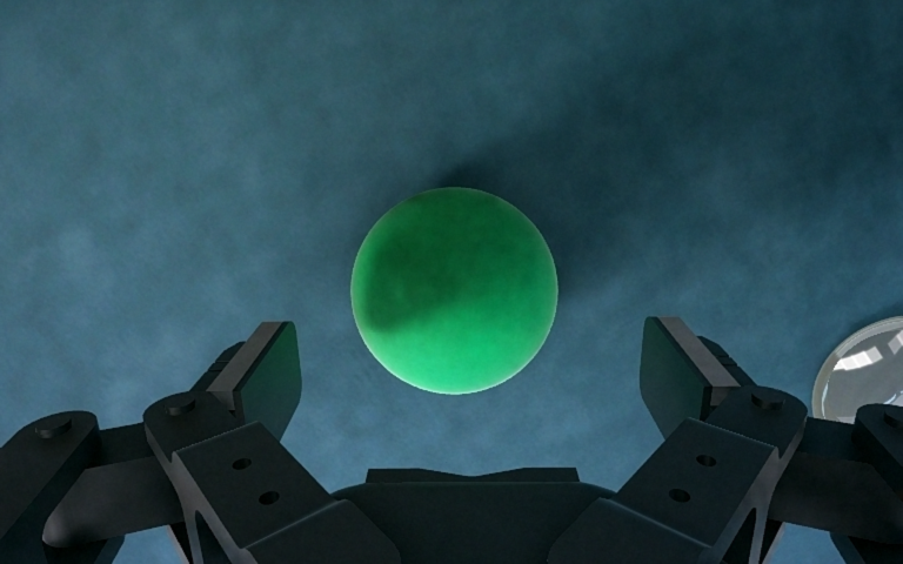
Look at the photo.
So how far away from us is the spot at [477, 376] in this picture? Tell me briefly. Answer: 168 millimeters from the camera.
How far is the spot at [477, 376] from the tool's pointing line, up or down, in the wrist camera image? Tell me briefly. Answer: Target offset 14 millimeters down.
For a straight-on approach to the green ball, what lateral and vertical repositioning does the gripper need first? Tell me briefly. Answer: 10 millimeters to the left and 15 millimeters up, roughly.
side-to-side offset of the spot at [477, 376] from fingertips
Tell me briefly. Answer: That's 3 millimeters to the right.
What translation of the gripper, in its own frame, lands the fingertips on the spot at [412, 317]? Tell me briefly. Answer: 15 millimeters to the left, 5 millimeters up and 6 millimeters forward.
